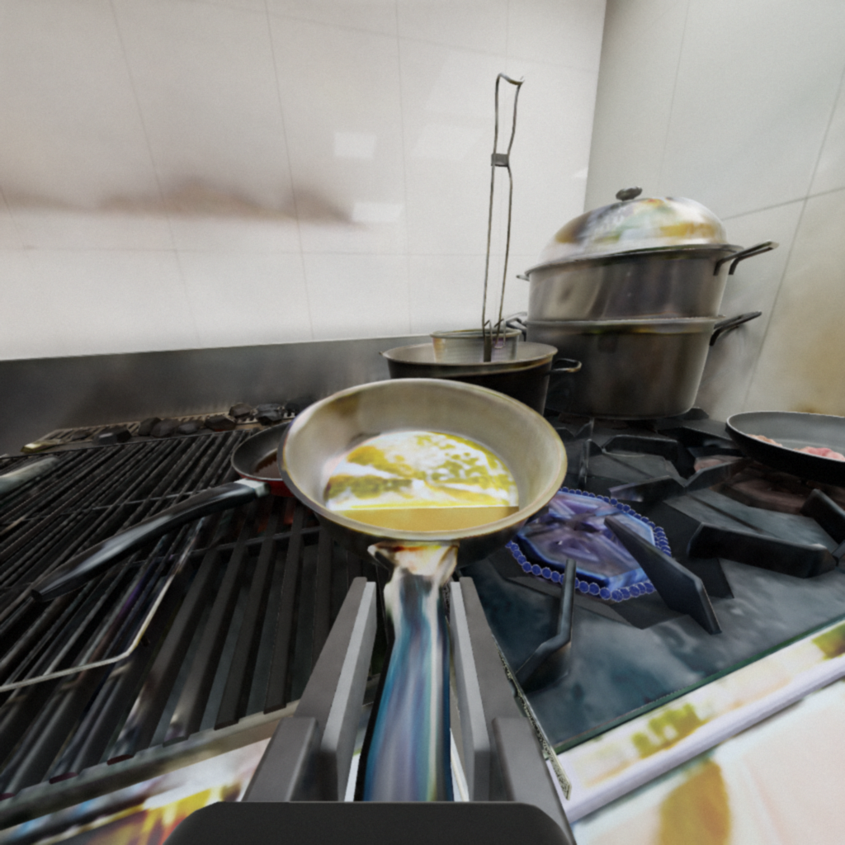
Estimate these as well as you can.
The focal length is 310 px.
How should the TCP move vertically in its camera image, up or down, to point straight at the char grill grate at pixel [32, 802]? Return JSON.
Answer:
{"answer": "down"}
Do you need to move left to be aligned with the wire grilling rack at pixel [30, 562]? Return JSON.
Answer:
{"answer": true}
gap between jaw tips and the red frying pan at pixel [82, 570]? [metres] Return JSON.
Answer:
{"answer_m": 0.234}
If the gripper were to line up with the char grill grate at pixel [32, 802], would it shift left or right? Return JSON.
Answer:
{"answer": "left"}
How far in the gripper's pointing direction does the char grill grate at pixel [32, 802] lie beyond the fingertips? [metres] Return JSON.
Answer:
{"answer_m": 0.030}
